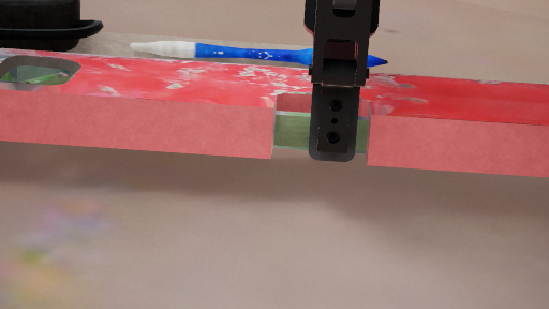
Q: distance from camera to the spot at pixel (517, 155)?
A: 76.8 cm
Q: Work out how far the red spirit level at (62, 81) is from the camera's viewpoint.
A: 80.0 cm
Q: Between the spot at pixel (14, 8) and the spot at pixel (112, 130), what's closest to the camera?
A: the spot at pixel (112, 130)
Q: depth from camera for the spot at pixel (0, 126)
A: 77.2 cm
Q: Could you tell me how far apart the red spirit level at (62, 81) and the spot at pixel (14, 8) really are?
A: 13.3 cm
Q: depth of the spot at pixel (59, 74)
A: 80.4 cm
